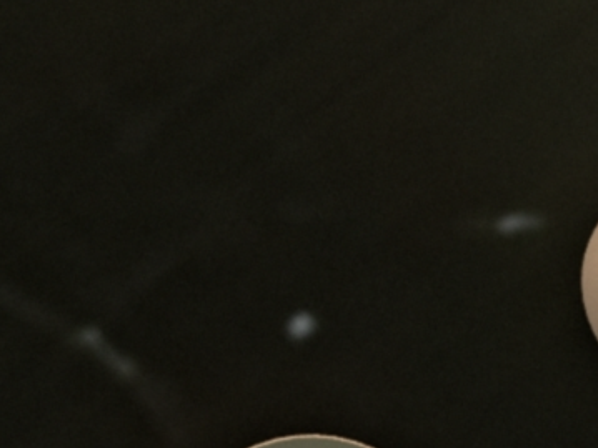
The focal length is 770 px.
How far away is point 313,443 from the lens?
10.8cm

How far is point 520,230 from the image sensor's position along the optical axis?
13.6 cm

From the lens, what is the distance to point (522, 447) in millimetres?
122

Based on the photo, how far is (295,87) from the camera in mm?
147

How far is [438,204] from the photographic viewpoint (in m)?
0.138

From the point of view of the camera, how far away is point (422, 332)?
0.424 ft

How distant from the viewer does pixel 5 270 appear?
134mm

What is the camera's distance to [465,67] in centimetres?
14.8

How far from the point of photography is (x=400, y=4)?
6.04 inches

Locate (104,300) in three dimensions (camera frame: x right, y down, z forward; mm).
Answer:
(-34, 13, 132)

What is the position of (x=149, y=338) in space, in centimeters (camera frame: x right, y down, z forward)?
(-2.6, 2.0, 12.9)

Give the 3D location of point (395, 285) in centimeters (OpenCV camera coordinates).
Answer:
(1.7, 1.1, 13.2)
